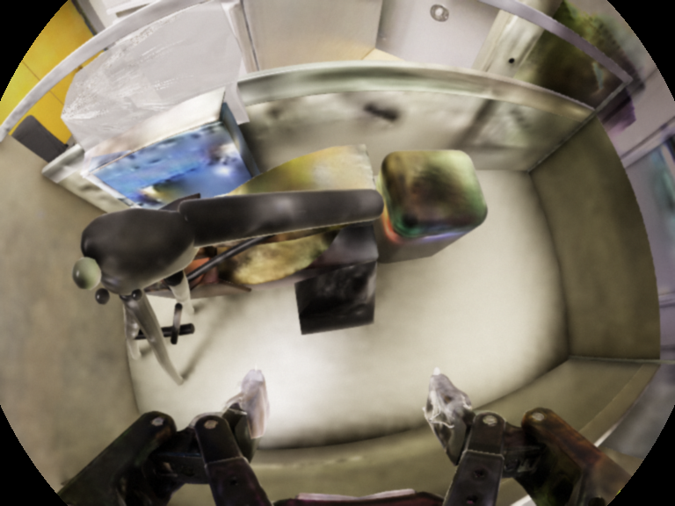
The lateral move that lines the hand up with the small black container at (327, 303) is 0.5 inches to the left.
Looking through the wrist camera, the vertical separation between the gripper's forward line and the surface at (57, 303) is 0.6 inches up.
The alignment correction needed for the surface at (574, 295) in the gripper's own frame is 13.6 inches to the right and 0.1 inches up.
The small black container at (327, 303) lies ahead of the gripper tips, along the gripper axis, by 1.8 inches.
Taken left-right from the claw, the surface at (76, 330) is located 11.7 inches to the left.
The lateral shift required before the jaws line up with the surface at (57, 303) is 11.8 inches to the left.
